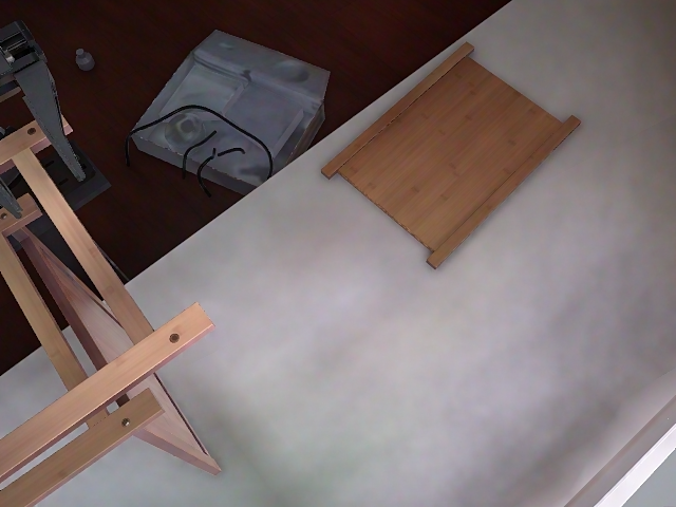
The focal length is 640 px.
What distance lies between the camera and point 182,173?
1.44 meters

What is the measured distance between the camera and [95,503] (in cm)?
77.5

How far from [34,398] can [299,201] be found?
0.44 metres

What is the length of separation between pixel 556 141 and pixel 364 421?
1.633ft

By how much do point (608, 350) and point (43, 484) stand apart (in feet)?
2.22

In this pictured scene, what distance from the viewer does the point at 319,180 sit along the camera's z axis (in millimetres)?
947

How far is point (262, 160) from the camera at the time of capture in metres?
1.51

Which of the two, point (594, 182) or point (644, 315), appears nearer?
point (644, 315)

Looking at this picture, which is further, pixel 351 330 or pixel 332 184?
pixel 332 184

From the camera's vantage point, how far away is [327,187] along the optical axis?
3.089 feet

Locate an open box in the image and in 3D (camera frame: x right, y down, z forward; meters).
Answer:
[220, 50], at (-0.288, -0.497, 1.571)

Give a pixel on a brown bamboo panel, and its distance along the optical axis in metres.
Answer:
[462, 126], 0.970 metres

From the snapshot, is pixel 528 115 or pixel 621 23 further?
pixel 621 23

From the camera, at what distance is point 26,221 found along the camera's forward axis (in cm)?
54.5

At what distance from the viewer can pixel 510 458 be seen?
0.78m

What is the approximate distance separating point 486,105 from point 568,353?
394mm

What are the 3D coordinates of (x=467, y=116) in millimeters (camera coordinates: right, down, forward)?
(197, -208, 977)

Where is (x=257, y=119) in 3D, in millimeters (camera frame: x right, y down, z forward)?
(-189, -313, 1506)

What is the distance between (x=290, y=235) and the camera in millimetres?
912
